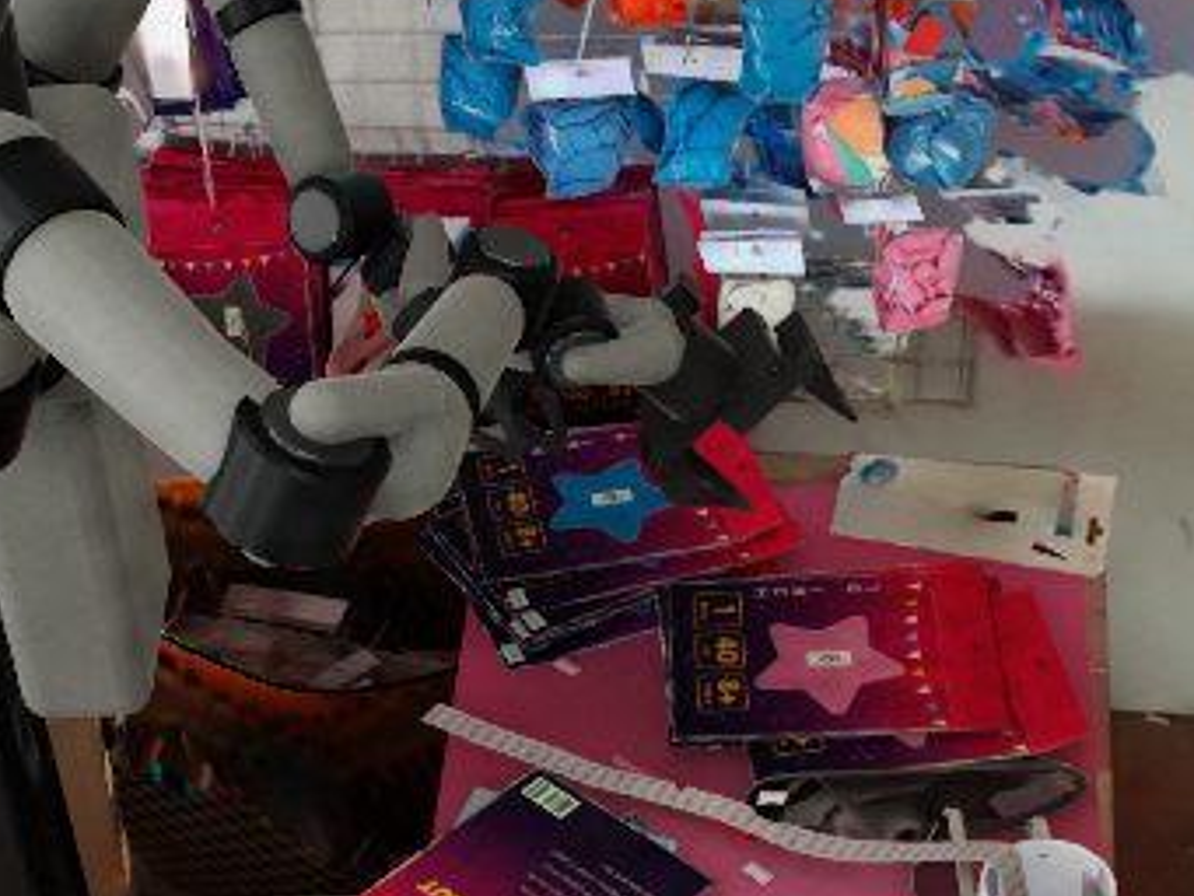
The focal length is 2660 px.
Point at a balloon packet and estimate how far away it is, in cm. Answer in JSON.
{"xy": [761, 684], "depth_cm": 192.1}
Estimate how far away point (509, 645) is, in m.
2.016
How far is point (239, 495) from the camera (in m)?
1.394
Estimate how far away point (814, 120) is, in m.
2.227
